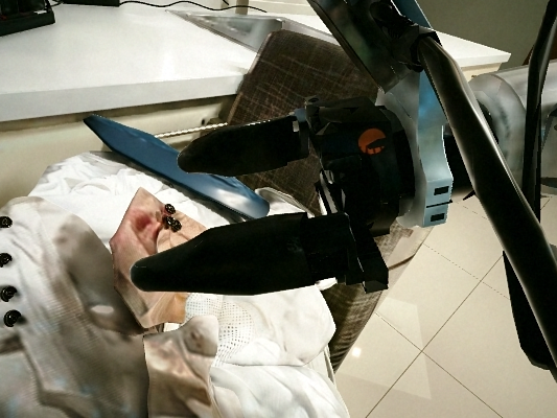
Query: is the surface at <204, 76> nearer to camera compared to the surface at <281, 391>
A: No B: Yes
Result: A
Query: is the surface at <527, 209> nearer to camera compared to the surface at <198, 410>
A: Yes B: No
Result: A
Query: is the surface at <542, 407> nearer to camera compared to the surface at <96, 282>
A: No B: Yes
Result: A
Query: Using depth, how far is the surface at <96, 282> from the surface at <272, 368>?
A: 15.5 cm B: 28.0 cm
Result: A
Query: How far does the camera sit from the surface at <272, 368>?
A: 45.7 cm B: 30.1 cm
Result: B
